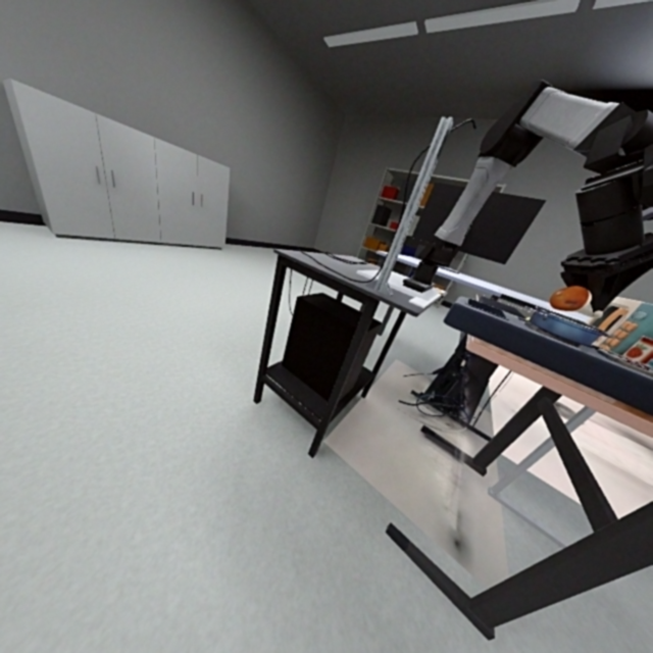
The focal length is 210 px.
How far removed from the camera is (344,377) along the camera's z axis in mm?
626

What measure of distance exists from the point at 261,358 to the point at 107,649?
66.9 centimetres

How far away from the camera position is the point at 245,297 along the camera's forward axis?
74.99 inches

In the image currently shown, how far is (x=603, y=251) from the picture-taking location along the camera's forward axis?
0.330 metres

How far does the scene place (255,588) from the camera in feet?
1.630

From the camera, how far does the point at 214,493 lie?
0.630 metres

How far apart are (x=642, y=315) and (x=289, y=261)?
891mm

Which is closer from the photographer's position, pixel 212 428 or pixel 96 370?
pixel 212 428

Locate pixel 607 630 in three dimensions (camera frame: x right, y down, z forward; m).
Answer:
(0.808, 0.872, 0.603)

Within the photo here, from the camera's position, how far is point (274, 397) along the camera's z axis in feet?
3.300

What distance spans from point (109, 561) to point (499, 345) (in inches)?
37.28

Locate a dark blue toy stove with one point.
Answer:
[608,375]

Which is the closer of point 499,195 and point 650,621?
point 650,621

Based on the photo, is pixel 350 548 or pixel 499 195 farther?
pixel 499 195

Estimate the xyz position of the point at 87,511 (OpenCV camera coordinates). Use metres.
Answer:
(-0.603, 0.467, 0.529)

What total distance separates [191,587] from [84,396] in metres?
0.734

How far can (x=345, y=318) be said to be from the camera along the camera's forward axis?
2.408ft

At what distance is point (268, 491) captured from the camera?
2.202 ft
